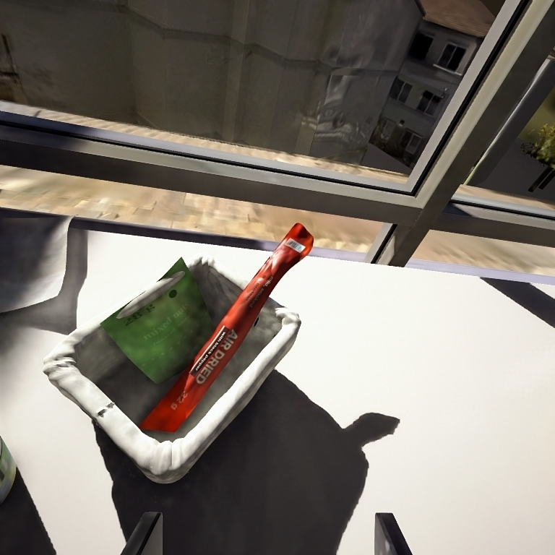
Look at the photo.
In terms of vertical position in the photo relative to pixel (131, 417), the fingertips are further down.
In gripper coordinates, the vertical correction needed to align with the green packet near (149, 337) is 45 mm up.
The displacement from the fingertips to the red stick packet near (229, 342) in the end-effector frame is 44 mm to the left, 37 mm up and 173 mm forward.
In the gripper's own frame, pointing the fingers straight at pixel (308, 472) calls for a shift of 34 mm to the right and 87 mm down.
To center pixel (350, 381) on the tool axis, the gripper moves 92 mm to the right and 27 mm down.
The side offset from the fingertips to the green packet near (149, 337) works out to 118 mm to the left.
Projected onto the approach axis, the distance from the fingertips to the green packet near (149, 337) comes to 163 mm.
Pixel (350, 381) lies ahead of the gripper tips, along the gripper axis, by 245 mm.
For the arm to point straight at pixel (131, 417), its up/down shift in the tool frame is 29 mm down.
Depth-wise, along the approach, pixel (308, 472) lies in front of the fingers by 164 mm.
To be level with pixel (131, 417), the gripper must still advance 155 mm.
